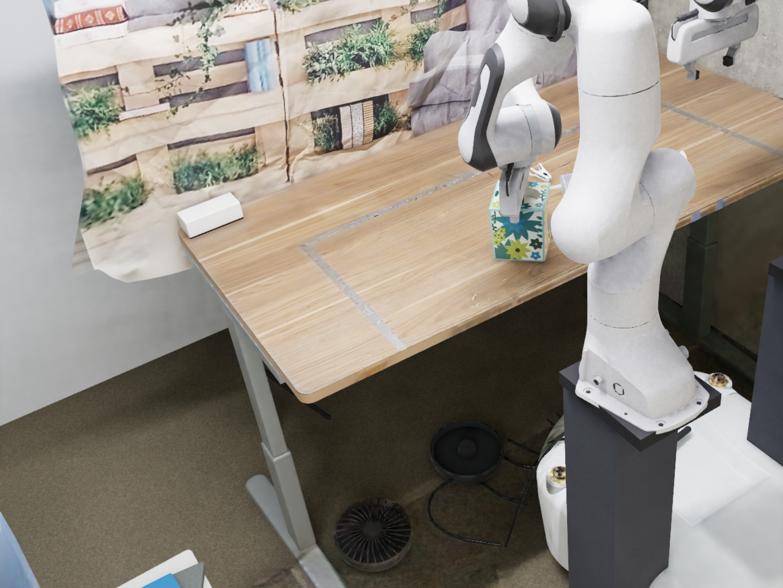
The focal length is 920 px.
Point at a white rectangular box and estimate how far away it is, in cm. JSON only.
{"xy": [230, 209], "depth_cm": 216.0}
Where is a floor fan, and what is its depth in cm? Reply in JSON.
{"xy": [385, 527], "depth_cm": 239.1}
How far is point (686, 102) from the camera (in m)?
2.364
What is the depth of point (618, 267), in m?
1.405
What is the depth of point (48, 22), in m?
2.551
